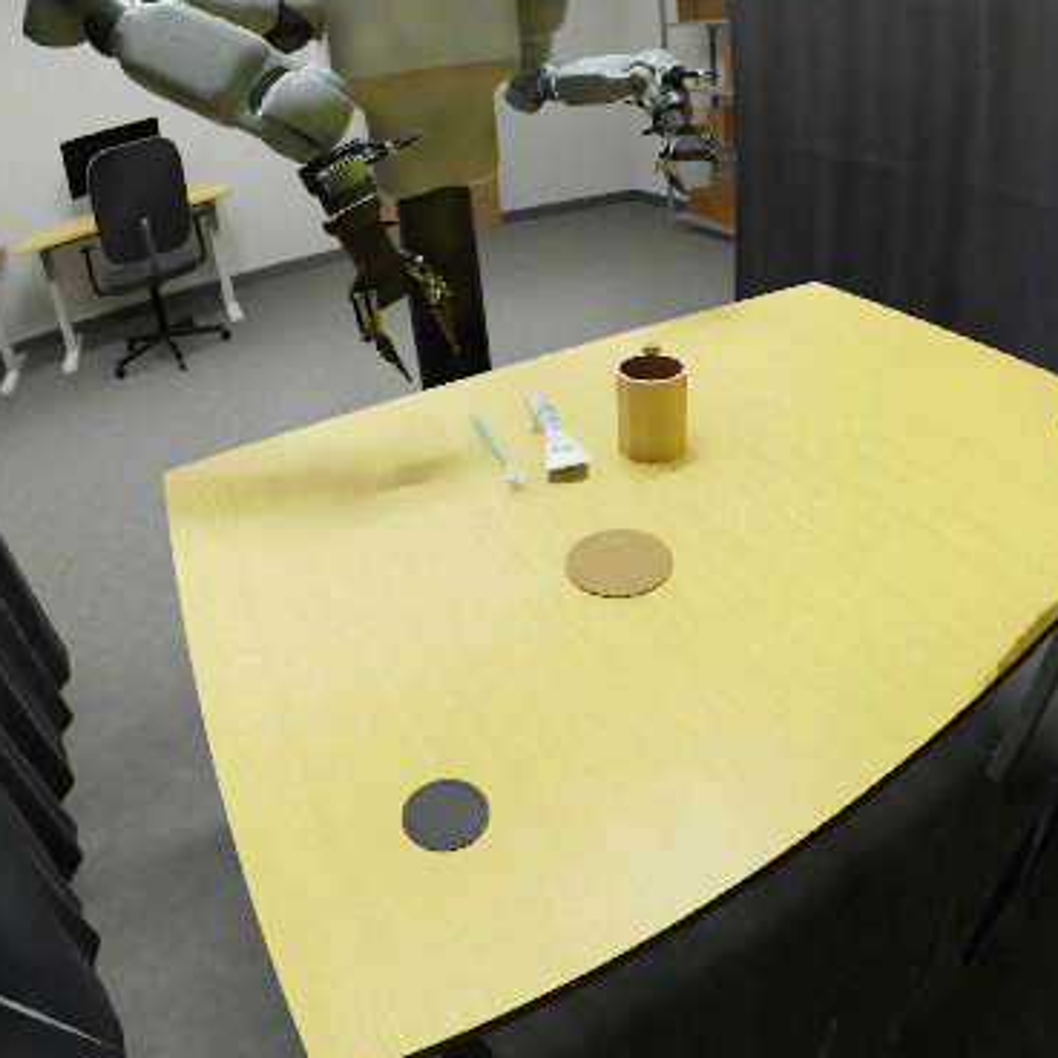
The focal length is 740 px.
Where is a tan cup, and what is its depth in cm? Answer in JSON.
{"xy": [648, 424], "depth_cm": 81.2}
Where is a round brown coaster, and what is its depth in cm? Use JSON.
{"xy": [616, 559], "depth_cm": 69.1}
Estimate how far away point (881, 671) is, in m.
0.534
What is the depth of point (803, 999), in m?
0.850
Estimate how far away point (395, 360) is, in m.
0.792
